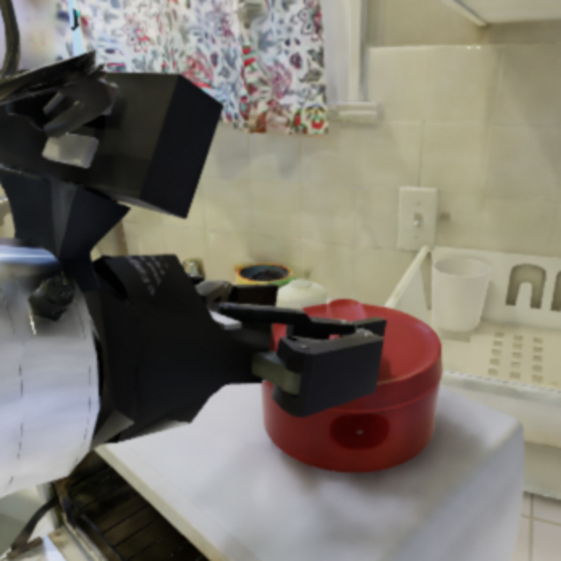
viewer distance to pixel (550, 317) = 86.0cm
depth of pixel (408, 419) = 30.2cm
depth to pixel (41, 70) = 10.1cm
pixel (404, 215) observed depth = 93.8cm
